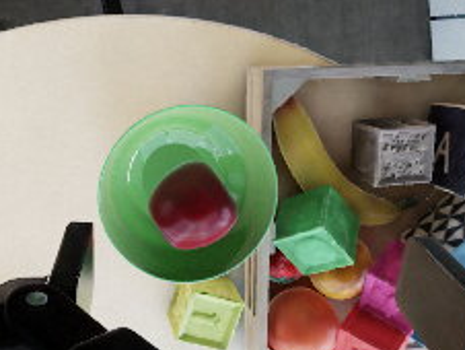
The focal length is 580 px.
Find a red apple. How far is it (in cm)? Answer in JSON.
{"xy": [192, 194], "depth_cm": 49.4}
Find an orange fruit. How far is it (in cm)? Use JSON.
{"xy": [297, 328], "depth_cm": 54.6}
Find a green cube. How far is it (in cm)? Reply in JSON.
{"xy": [322, 217], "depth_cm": 50.9}
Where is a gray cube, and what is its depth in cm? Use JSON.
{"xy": [412, 147], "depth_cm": 52.7}
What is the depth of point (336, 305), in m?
0.616
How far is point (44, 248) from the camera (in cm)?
56.6
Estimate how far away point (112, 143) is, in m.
0.548
